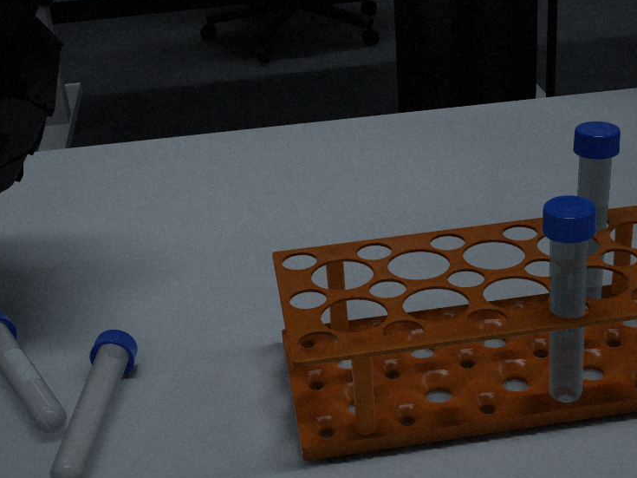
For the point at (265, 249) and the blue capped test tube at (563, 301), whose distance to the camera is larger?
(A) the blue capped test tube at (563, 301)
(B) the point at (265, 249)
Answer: B
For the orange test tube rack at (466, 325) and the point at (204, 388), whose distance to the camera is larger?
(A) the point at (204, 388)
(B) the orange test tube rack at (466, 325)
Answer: A
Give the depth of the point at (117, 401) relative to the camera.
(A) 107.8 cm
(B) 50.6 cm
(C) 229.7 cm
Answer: B
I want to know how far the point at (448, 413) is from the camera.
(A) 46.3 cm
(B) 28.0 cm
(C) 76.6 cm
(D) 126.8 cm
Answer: A
